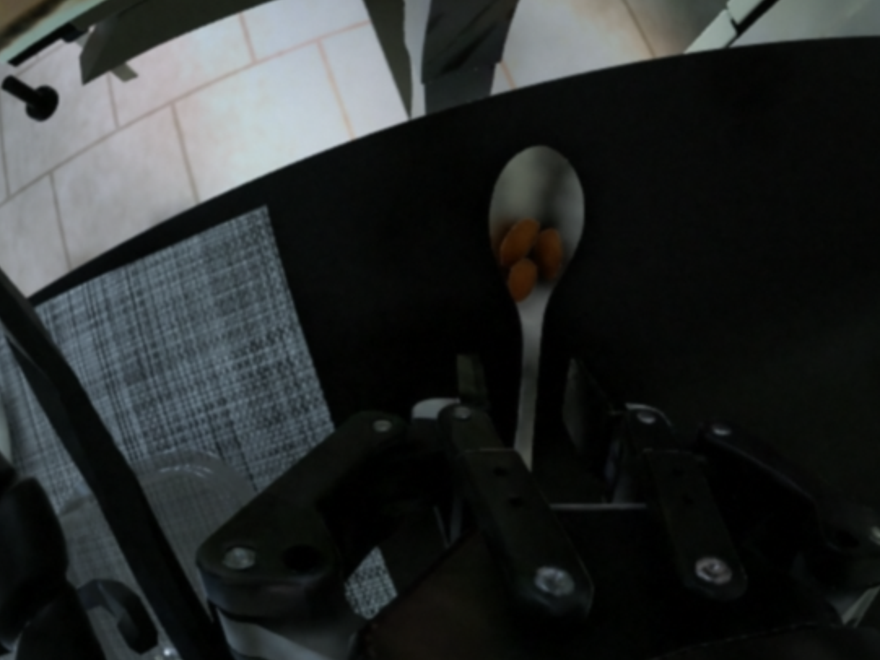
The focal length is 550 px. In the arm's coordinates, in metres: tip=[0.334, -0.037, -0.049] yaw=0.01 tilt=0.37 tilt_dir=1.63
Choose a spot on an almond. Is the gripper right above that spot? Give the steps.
Almond: at (516, 244)
Where the gripper would land: (509, 379)
Offset right in the image ≈ -0.002 m
Offset up in the image ≈ 0.047 m
Image right, in the arm's axes = (cos(yaw), sin(yaw)) = (cos(0.01), sin(0.01)) = (1.000, 0.010)
Image up, in the arm's axes = (-sin(yaw), cos(yaw)) = (-0.010, 1.000)
Move = offset right · image right + offset up · image up = -0.002 · (1.000, 0.010) + 0.047 · (-0.010, 1.000) = (-0.002, 0.047) m
Goal = tip + move = (0.334, -0.037) + (-0.002, 0.047) = (0.332, 0.010) m
Length of the move = √((-0.002)² + 0.047²) = 0.047 m
Lined up (within 0.02 m)? 0.047 ≥ 0.02, so no
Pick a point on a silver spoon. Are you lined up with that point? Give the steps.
Silver spoon: at (544, 197)
Where the gripper would land: (509, 379)
Offset right in the image ≈ 0.009 m
Offset up in the image ≈ 0.066 m
Image right, in the arm's axes = (cos(yaw), sin(yaw)) = (cos(0.01), sin(0.01)) = (1.000, 0.010)
Image up, in the arm's axes = (-sin(yaw), cos(yaw)) = (-0.010, 1.000)
Move = offset right · image right + offset up · image up = 0.009 · (1.000, 0.010) + 0.066 · (-0.010, 1.000) = (0.008, 0.066) m
Goal = tip + move = (0.334, -0.037) + (0.008, 0.066) = (0.342, 0.029) m
Length of the move = √(0.008² + 0.066²) = 0.066 m
Lined up (within 0.02 m)? 0.066 ≥ 0.02, so no
